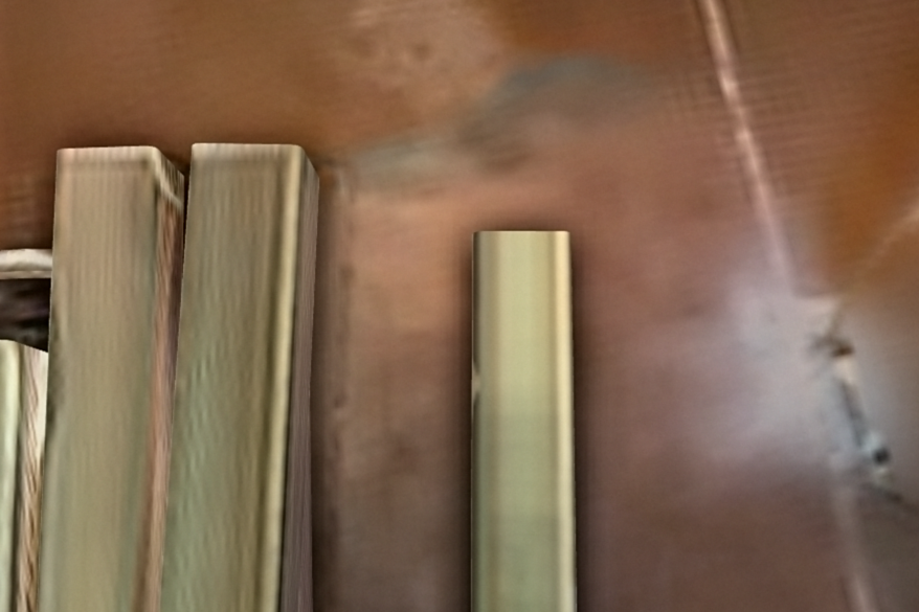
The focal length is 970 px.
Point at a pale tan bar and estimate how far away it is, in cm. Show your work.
Position in the image: (245, 538)
Edges: (166, 503), (304, 509)
Apparent size = sqrt((304 - 166)**2 + (509 - 503)**2) = 138 px
Real size ~ 1.5 cm
Distance from the camera = focal length * real size / apparent size = 970 * 1.5 / 138 = 10.5 cm
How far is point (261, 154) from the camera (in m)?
0.105
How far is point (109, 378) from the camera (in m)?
0.113
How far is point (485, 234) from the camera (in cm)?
11.7
